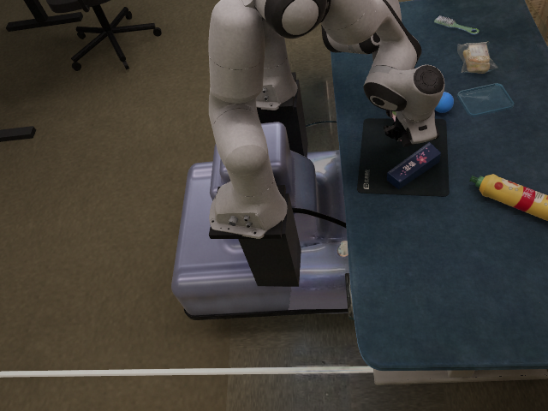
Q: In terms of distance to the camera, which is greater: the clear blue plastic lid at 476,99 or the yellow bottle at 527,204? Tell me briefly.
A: The clear blue plastic lid sits farther back.
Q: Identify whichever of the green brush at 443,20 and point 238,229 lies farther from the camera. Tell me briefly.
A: Farther: the green brush at 443,20
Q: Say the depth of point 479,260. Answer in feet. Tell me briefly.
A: 3.9 feet, roughly.
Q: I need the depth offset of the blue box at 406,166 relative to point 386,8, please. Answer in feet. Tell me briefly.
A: The blue box at 406,166 is 1.1 feet farther back.
